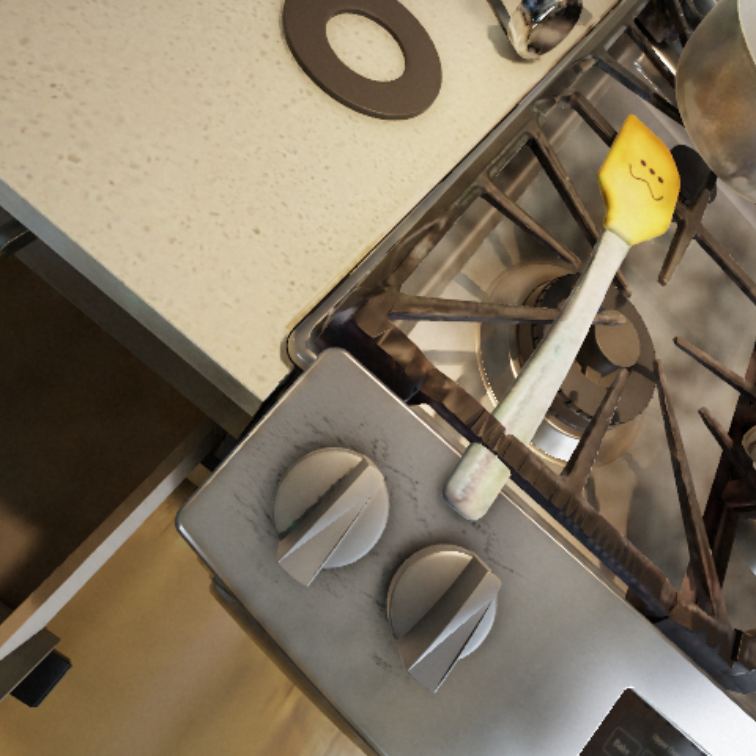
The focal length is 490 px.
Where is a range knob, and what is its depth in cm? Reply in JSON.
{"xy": [309, 523], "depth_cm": 19.3}
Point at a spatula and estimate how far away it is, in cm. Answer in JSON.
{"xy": [624, 183], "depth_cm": 32.0}
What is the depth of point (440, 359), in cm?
32.2
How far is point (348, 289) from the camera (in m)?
0.26
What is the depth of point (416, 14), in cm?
36.4
